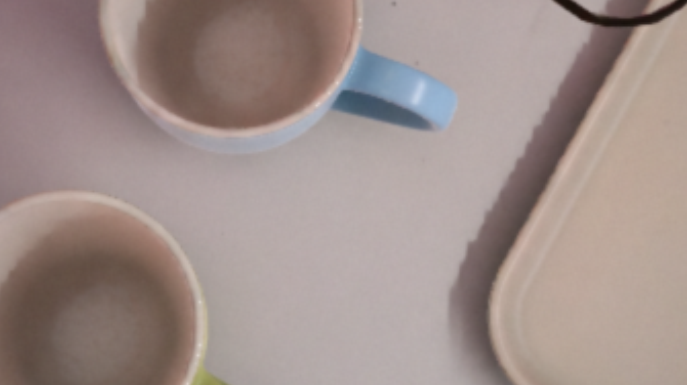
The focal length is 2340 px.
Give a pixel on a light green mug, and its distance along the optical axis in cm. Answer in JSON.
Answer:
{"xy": [87, 308], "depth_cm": 81.3}

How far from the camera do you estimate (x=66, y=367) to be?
0.811m

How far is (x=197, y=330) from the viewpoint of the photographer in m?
0.716

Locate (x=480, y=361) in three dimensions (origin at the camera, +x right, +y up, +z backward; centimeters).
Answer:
(4.8, -5.9, -82.1)

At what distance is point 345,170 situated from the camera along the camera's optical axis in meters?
0.827

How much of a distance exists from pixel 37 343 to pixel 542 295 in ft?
0.577

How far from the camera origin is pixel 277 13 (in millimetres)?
823

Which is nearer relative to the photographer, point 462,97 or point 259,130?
point 259,130

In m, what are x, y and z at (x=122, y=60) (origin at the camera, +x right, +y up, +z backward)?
(-0.069, 0.041, -0.730)

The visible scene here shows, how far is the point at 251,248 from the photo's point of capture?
0.823 meters

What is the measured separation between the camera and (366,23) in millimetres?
832

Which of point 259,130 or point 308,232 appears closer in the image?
point 259,130

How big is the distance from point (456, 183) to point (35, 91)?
5.99 inches

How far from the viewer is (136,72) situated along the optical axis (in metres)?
0.786

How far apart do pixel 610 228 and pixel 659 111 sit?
45 mm

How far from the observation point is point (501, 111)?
32.66 inches

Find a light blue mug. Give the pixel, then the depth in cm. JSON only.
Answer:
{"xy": [251, 62], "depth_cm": 82.3}

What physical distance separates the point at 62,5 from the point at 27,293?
0.344 ft
